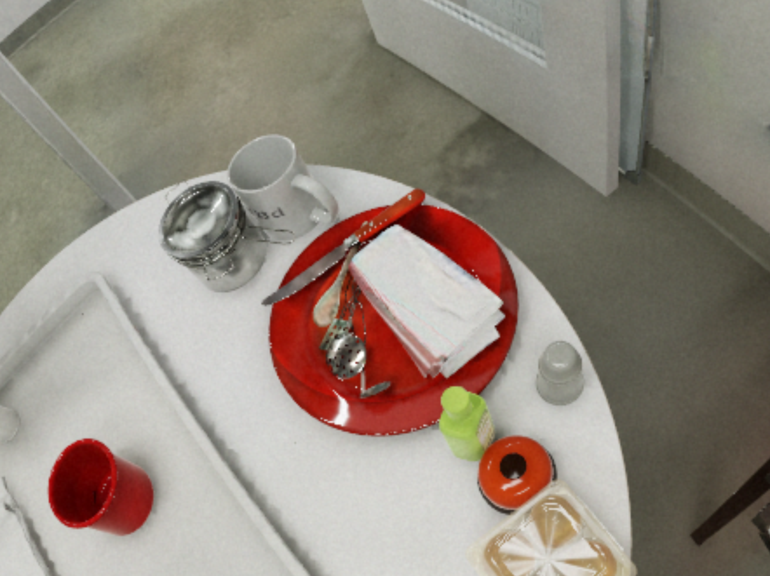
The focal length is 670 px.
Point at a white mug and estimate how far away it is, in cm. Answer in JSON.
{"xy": [274, 166], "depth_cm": 74.6}
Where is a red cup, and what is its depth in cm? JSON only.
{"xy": [122, 484], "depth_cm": 60.6}
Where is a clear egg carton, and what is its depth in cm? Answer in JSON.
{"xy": [570, 568], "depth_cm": 48.2}
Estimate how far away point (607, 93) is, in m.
1.21
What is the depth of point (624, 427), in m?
1.31
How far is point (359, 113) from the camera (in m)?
1.82
